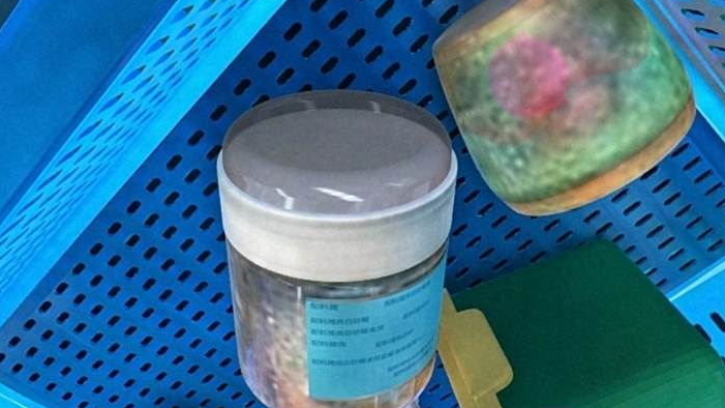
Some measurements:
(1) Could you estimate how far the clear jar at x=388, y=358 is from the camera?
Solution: 194 mm
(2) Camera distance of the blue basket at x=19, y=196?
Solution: 126 mm
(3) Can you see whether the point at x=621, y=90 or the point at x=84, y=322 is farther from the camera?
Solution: the point at x=84, y=322
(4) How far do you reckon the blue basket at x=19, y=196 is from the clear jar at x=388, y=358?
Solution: 109 mm
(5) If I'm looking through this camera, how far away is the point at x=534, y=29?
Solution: 168 mm
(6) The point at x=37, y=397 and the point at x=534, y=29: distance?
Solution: 245 mm
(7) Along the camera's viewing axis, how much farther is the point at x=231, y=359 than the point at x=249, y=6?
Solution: 83 mm
